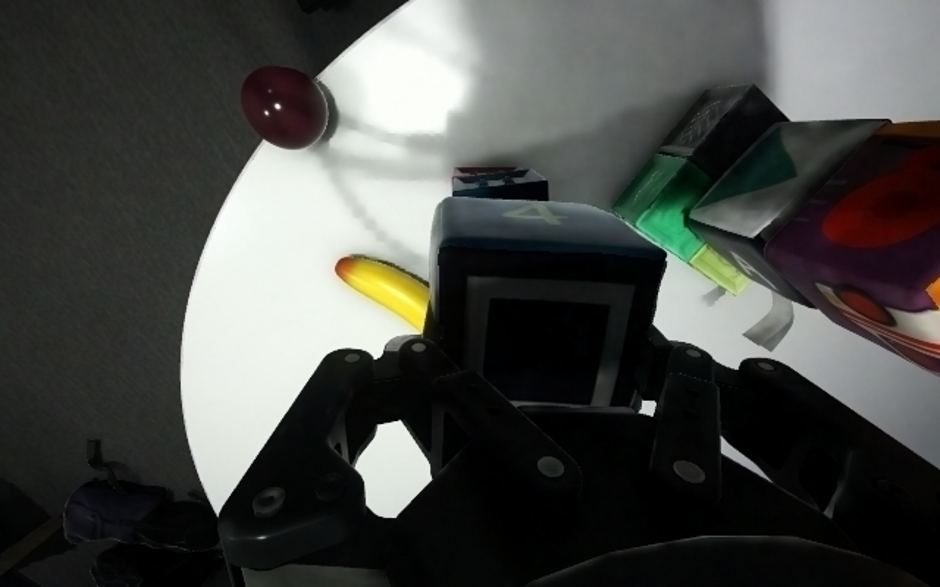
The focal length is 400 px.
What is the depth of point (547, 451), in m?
0.078
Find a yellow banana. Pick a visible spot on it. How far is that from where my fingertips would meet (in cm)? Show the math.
Where the fingertips would meet: pixel (527, 314), depth ≈ 17.4 cm
Yellow banana: pixel (413, 304), depth ≈ 33.3 cm
Forward = object depth − fingertip depth = 33.3 − 17.4 = 15.9 cm
Right of the fingertips ≈ -7.1 cm
Down from the fingertips ≈ 0.0 cm
Straight-line distance = √(forward² + right² + down²) = √(15.9² + (-7.1)² + 0.0²) = 17.4 cm
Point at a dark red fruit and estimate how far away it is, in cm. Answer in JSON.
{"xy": [269, 110], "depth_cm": 25.8}
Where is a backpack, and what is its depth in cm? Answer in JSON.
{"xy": [163, 529], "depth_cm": 142.4}
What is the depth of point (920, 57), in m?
0.299
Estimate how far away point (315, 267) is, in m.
0.354
